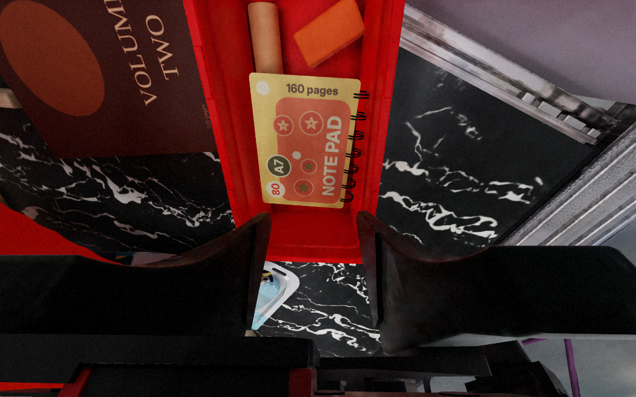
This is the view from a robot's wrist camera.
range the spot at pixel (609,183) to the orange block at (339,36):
305 millimetres
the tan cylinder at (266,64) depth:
167 millimetres
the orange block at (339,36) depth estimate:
147 millimetres
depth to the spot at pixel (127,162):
238 millimetres
